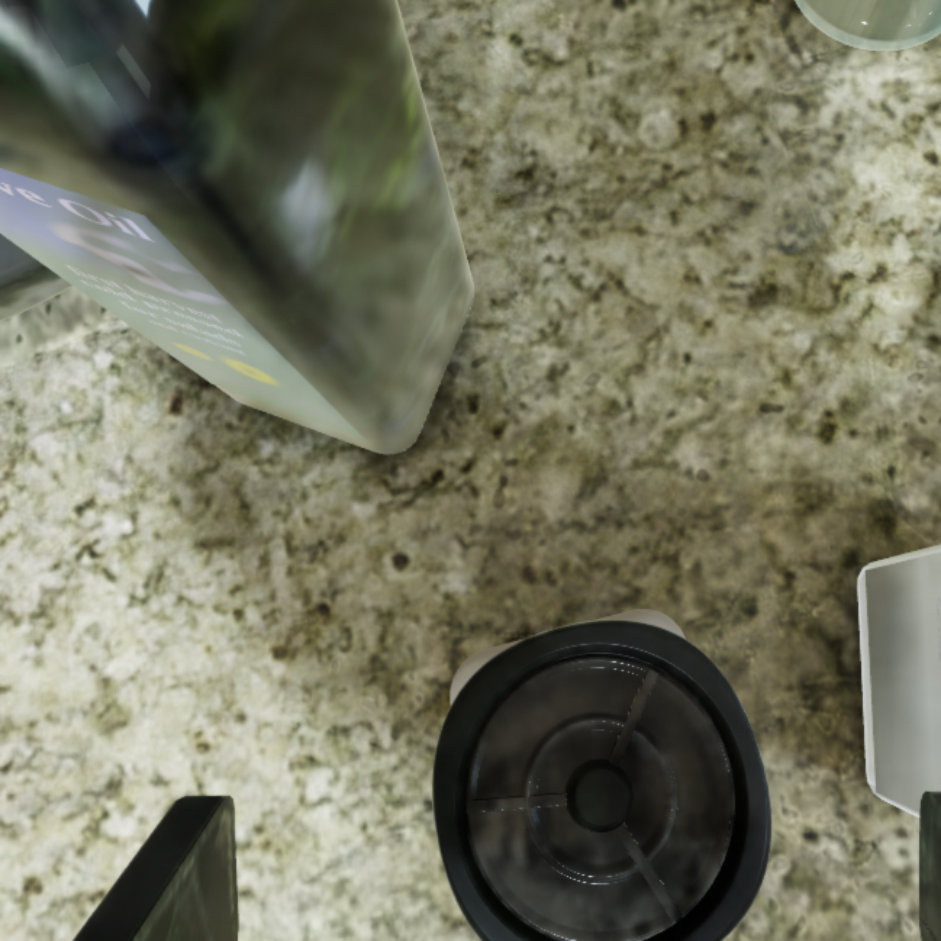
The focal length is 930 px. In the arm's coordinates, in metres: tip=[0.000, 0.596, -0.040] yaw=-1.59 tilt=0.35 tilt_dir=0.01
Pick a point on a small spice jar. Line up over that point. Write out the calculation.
Small spice jar: at (574, 808)
Going straight down, the gripper lands at: (576, 804)
Error right in the image ≈ 0.000 m
Error up in the image ≈ 0.000 m
Image right, in the arm's axes = (cos(yaw), sin(yaw)) = (cos(-1.59), sin(-1.59)) = (-0.019, -1.000)
Image up, in the arm's axes = (-sin(yaw), cos(yaw)) = (1.000, -0.019)
Move = error right × image right + error up × image up = 0.000 × (-0.019, -1.000) + 0.000 × (1.000, -0.019) = (0.000, 0.000) m
New position = tip + move = (0.000, 0.596) + (0.000, 0.000) = (0.000, 0.596) m
Distance to move = √(0.000² + 0.000²) = 0.000 m
Already lined up (within 0.02 m)? 0.000 < 0.02, so yes
